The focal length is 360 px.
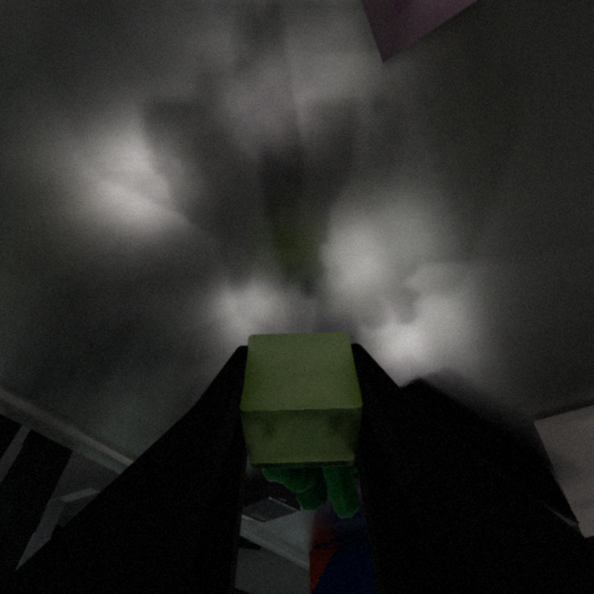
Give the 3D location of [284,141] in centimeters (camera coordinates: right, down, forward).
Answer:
(-0.4, -4.6, 10.6)

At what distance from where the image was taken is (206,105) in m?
0.099

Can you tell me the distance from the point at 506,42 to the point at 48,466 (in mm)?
730

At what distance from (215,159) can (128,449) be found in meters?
0.198

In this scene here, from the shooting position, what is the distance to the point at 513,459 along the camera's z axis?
0.211 m

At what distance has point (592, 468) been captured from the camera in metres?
0.234

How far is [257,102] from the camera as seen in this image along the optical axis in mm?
99

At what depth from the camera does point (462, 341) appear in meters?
0.163

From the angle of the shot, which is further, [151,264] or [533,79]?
[151,264]

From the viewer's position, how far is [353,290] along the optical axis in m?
0.143

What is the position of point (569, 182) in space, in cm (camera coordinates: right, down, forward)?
(8.8, -3.7, 11.5)

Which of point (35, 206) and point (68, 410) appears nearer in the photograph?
point (35, 206)

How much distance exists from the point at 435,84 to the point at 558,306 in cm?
10.9

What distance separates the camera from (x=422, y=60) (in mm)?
93

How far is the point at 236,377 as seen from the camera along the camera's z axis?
3.44 inches

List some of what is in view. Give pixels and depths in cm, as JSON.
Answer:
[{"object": "green toy cactus", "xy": [306, 416], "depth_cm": 8.9}]

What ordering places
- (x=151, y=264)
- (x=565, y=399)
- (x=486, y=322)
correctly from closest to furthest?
1. (x=151, y=264)
2. (x=486, y=322)
3. (x=565, y=399)

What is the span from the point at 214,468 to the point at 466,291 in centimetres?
12.0
